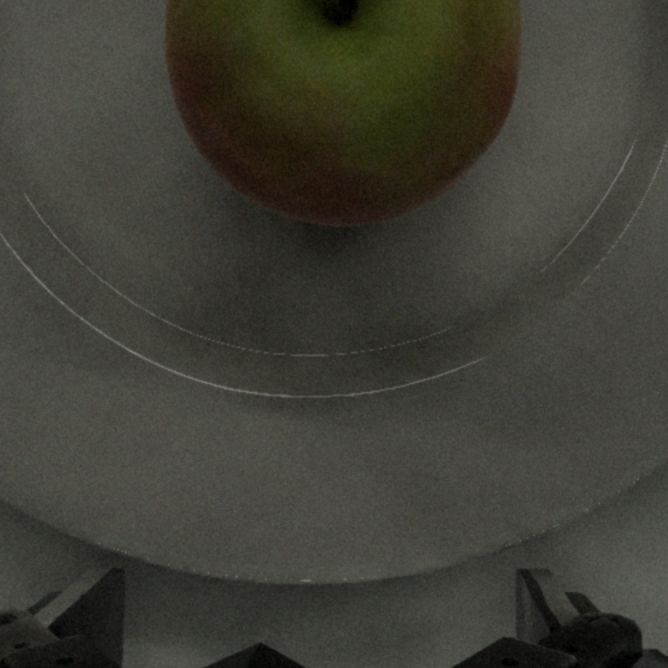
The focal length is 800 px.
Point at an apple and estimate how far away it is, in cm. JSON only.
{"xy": [304, 68], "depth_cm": 12.6}
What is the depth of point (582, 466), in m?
0.17
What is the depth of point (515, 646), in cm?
11.4
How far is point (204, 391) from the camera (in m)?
0.18
